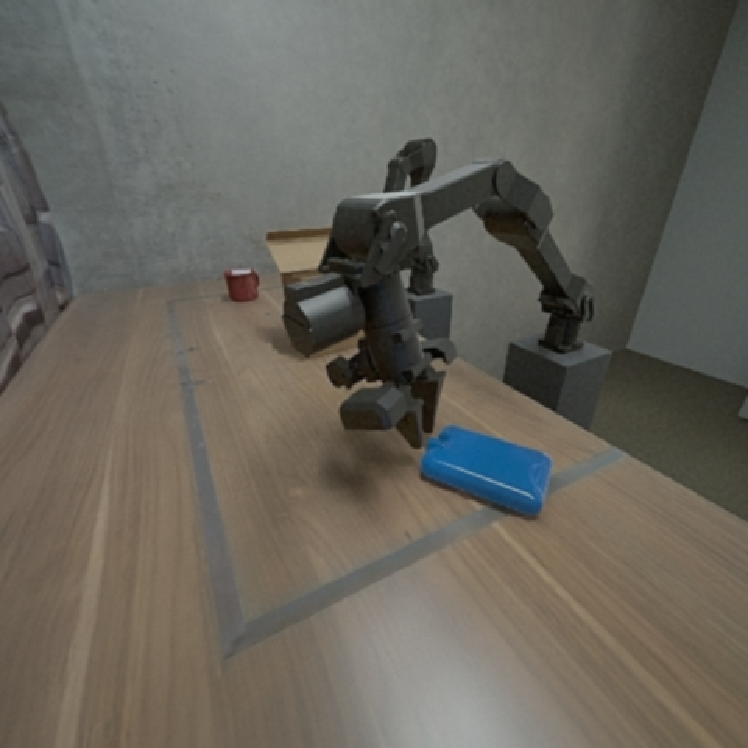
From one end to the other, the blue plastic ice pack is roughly 5.3 in.
